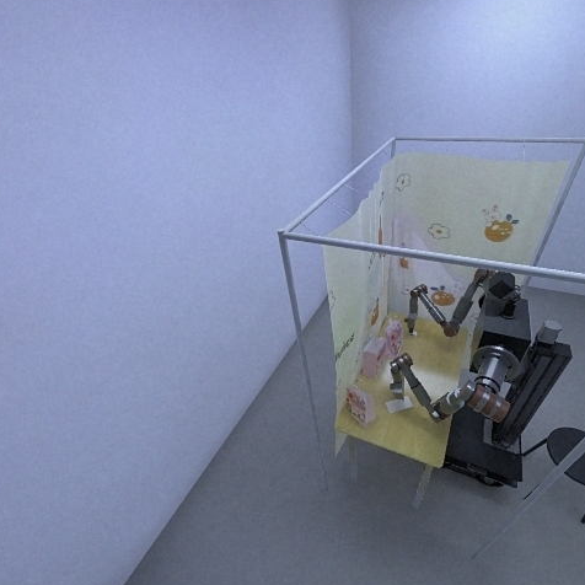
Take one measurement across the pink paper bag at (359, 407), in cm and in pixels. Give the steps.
Physical span ~ 20.0 cm
Endpoints: (358, 388), (361, 425)
Apparent span = sqrt((361 - 358)**2 + (425 - 388)**2) = 37 px
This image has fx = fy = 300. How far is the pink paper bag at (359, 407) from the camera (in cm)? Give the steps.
Distance = focal length * physical span / apparent span = 300 * 20.0 / 37 = 162.2 cm
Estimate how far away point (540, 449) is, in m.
2.140
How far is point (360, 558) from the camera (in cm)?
174.0
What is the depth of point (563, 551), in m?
1.705
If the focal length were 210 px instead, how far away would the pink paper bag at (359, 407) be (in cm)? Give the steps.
Distance = focal length * physical span / apparent span = 210 * 20.0 / 37 = 113.5 cm
